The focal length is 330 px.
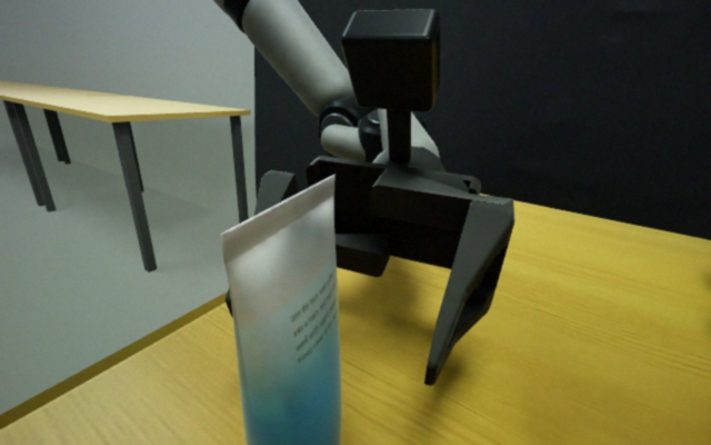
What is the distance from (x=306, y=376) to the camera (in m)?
0.09

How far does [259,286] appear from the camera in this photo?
76 mm

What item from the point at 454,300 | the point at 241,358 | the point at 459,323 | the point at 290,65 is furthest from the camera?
the point at 290,65

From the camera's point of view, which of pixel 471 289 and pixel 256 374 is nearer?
pixel 256 374

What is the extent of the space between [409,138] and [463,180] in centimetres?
4.2

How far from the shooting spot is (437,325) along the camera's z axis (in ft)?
0.42

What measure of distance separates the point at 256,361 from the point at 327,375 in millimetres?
32

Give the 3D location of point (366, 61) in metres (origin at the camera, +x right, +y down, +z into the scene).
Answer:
(0.005, -0.074, 0.154)

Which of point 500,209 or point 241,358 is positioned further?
point 500,209

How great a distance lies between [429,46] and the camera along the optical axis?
13.9 cm

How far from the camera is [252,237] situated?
0.07 m

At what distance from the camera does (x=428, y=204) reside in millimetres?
170

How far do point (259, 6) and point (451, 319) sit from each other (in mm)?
321

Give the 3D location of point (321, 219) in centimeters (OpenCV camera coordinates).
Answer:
(-1.0, -0.1, 10.3)

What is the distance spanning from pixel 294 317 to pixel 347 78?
0.933 feet

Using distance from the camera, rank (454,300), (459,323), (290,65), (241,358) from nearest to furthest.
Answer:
(241,358) → (454,300) → (459,323) → (290,65)

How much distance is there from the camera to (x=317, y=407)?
101 mm

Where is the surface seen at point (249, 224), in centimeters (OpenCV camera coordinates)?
(-2.3, 0.0, 7.2)

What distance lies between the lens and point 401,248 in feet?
0.73

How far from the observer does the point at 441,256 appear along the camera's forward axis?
21.3 centimetres

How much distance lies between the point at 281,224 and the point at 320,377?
50 mm

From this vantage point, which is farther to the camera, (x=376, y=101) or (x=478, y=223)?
(x=376, y=101)
